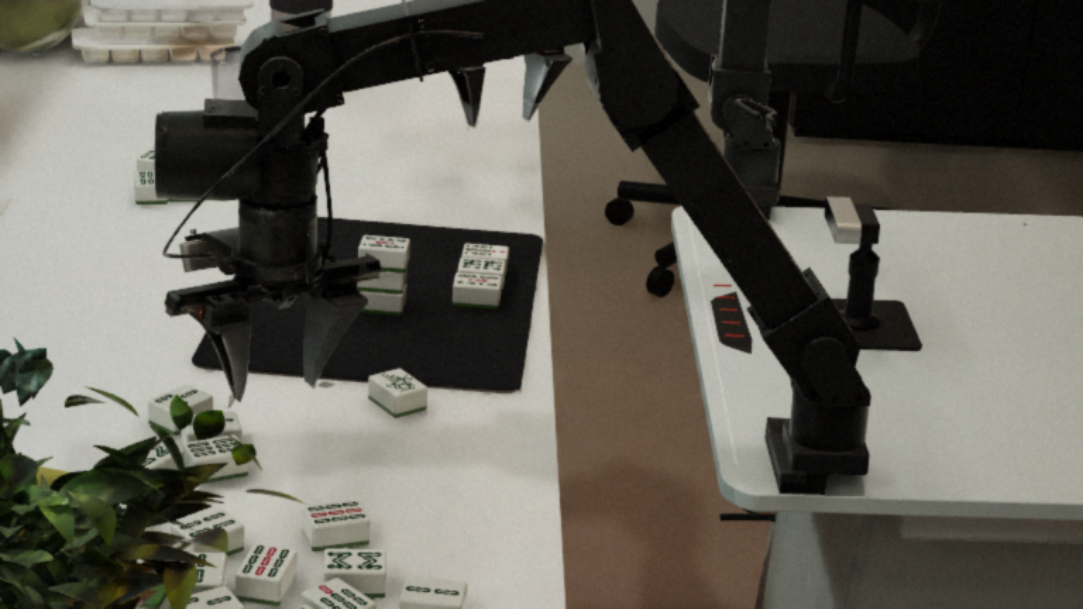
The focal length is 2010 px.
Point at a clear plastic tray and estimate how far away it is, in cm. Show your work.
Position in the image: (103, 31)
Endpoints: (84, 21), (236, 28)
Apparent span = √((236 - 84)² + (28 - 21)²) = 152 px
Real span ≈ 18.8 cm
Distance from the camera = focal length · real span / apparent span = 2010 · 18.8 / 152 = 248.6 cm
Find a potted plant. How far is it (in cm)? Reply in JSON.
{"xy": [59, 563], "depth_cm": 110.4}
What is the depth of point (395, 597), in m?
1.421
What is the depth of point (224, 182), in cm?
142.2
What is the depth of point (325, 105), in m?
1.416
